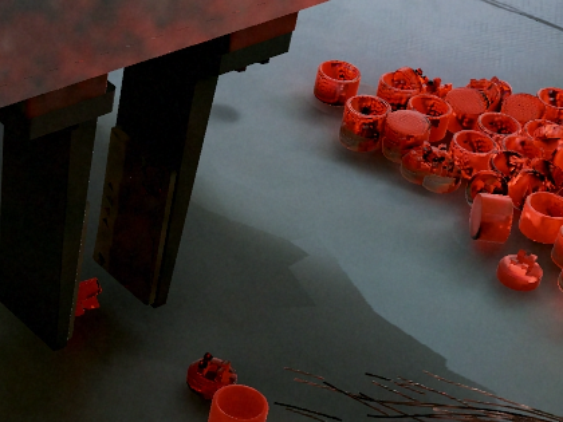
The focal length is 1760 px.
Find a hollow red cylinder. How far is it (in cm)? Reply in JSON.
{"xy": [236, 419], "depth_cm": 44.5}
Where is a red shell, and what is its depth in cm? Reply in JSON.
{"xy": [425, 103], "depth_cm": 58.2}
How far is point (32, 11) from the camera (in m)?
0.372
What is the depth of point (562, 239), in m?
0.526
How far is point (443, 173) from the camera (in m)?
0.558
